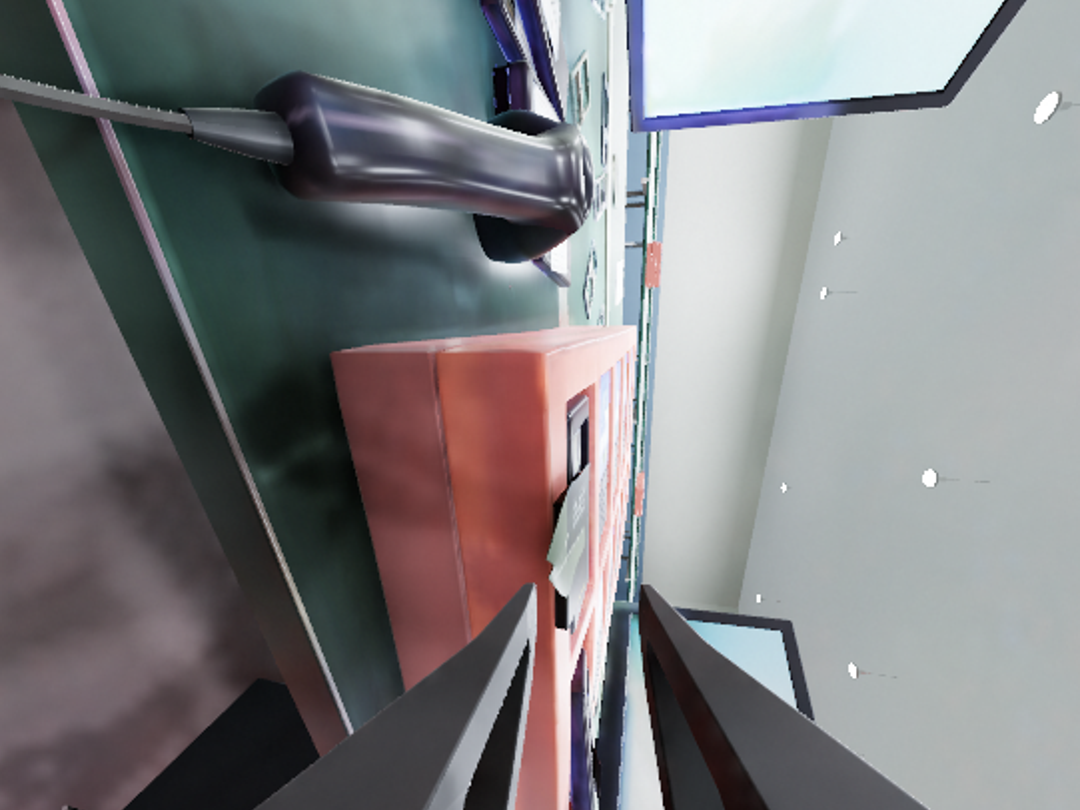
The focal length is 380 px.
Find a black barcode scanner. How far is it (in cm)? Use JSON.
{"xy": [358, 136], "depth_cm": 9.7}
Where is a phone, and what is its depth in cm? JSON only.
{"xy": [583, 787], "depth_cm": 20.2}
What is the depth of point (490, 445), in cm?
12.4
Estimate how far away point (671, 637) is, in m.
0.077
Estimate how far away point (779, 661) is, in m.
0.558
